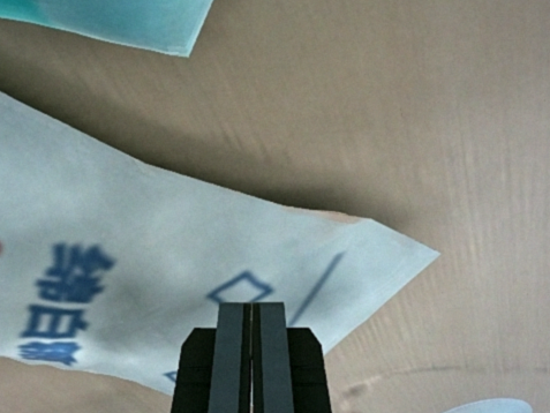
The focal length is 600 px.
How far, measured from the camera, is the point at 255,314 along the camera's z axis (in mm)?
119

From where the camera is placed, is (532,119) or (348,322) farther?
(348,322)

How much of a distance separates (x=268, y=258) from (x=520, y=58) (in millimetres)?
100

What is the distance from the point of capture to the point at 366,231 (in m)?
0.20

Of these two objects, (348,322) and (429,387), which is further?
(429,387)

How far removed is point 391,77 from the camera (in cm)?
18.6

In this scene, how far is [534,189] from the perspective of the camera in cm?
23.4

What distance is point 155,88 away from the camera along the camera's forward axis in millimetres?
175

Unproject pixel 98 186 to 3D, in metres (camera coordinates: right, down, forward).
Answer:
(-0.050, -0.006, 0.168)

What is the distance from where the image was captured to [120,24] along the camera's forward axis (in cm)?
11.4

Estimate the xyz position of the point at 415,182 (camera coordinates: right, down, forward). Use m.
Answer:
(0.051, -0.009, 0.221)

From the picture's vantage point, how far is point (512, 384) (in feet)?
1.18

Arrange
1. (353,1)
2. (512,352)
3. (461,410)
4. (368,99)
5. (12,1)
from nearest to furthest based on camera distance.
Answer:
1. (12,1)
2. (353,1)
3. (368,99)
4. (512,352)
5. (461,410)

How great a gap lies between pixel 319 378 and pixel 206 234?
0.08m

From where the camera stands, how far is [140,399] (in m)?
0.30

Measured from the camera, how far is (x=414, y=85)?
0.19 m

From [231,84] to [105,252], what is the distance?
6.3 centimetres

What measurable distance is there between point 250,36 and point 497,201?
4.88 inches

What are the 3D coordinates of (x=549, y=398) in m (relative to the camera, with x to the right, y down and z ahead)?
(0.173, 0.121, 0.381)

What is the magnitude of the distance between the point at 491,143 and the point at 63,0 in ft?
0.51

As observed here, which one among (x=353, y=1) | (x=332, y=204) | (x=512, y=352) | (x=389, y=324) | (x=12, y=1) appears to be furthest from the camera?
(x=512, y=352)

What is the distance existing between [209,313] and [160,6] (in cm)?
11.5
